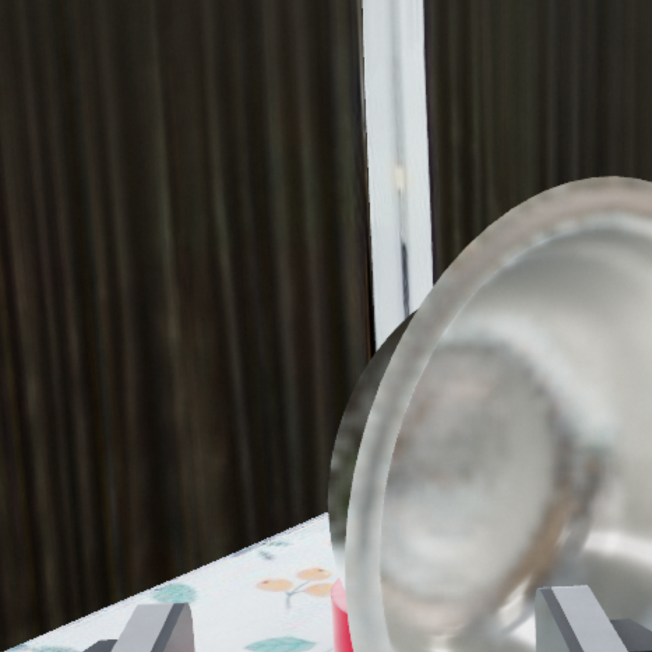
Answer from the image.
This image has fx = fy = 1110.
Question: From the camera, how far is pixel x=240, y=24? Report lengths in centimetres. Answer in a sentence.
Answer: Measured from the camera, pixel x=240, y=24 is 95.6 cm away.

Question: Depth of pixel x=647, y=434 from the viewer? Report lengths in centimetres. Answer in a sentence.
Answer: From the lens, pixel x=647, y=434 is about 27.5 cm away.

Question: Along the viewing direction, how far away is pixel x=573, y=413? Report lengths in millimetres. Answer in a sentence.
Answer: The range from the camera to pixel x=573, y=413 is 280 mm.

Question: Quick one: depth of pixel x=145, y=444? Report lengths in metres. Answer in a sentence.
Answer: Relative to the camera, pixel x=145, y=444 sits at a depth of 1.018 m.

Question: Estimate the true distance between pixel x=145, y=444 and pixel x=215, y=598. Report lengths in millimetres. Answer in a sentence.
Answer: As the crow flies, pixel x=145, y=444 to pixel x=215, y=598 is 416 mm.

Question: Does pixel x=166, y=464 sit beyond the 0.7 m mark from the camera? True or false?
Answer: true

